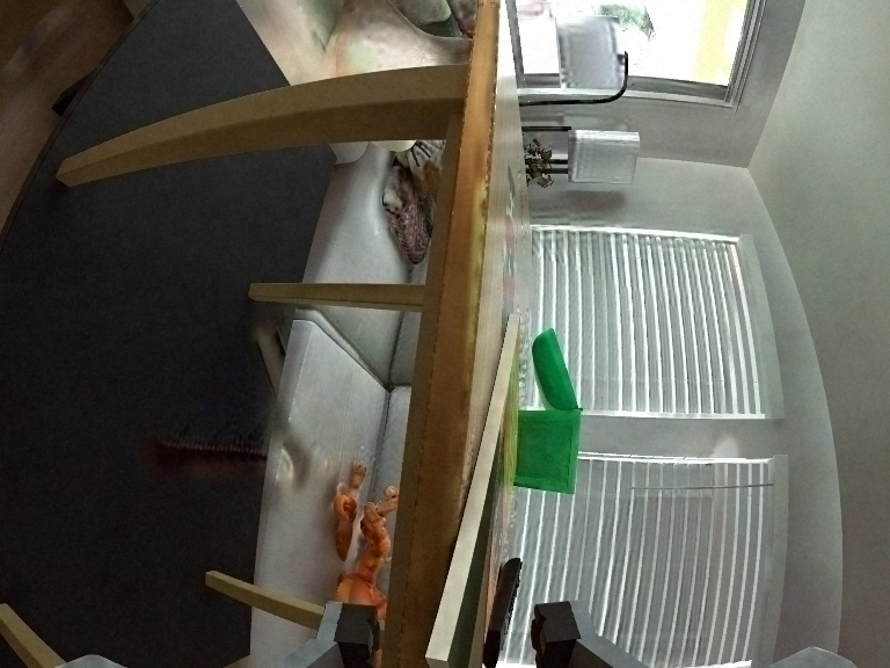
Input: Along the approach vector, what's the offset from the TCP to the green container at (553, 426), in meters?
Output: Around 0.259m forward.
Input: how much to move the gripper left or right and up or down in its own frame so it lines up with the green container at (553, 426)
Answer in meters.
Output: Move 0.094m right and 0.054m down.
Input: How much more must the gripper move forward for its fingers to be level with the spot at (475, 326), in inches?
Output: Approx. 1.9in.
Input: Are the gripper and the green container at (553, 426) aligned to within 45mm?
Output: No
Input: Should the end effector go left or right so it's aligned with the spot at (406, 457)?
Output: Confirmed: left.
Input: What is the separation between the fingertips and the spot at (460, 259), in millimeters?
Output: 118mm from the fingertips.
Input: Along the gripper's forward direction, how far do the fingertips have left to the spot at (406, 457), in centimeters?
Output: 7.9cm ahead.
